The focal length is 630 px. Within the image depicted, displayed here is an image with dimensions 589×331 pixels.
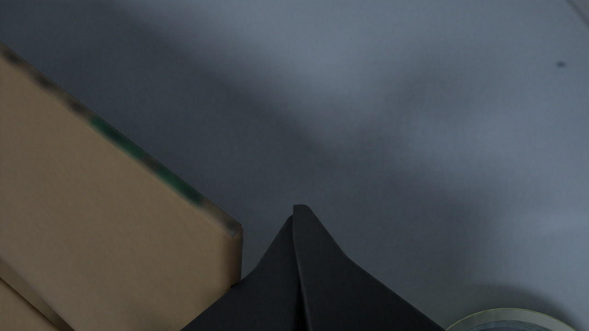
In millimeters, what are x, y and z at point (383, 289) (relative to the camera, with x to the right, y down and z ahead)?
(12, 16, 81)

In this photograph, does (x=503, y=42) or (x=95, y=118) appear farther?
(x=503, y=42)

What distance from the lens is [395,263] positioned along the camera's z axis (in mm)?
339

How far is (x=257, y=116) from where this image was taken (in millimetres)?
387

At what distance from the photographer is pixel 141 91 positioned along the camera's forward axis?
413mm

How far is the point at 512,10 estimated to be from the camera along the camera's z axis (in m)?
0.37

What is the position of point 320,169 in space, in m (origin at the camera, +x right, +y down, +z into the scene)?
(0.015, 0.003, 0.366)

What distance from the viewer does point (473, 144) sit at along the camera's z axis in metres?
0.35

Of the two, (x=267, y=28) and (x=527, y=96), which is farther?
(x=267, y=28)

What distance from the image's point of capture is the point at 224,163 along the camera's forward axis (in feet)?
1.25

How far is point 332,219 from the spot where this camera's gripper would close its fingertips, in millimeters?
224

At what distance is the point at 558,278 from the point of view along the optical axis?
317mm

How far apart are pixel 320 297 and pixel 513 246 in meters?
0.27

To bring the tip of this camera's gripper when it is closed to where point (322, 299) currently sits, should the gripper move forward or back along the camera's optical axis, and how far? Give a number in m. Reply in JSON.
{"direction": "back", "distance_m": 0.054}

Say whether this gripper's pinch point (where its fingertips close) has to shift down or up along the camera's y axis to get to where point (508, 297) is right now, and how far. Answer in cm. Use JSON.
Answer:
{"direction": "down", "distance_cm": 5.3}

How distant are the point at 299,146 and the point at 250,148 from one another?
0.102 feet

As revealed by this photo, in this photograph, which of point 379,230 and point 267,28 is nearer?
point 379,230

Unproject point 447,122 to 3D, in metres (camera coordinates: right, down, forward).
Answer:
(0.087, -0.025, 0.356)

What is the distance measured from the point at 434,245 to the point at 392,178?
0.04 metres

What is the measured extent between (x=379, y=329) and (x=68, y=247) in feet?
0.29

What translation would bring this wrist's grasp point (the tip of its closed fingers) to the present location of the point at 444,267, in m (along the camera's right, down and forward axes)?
(0.079, 0.039, 0.200)

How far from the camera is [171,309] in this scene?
113 mm

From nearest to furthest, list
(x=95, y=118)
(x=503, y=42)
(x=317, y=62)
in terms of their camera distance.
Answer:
(x=95, y=118), (x=503, y=42), (x=317, y=62)

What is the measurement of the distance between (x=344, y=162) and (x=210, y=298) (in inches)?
10.66

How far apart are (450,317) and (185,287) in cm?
25.0

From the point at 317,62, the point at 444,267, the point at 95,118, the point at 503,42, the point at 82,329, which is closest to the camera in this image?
the point at 95,118

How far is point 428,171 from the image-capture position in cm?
35.0
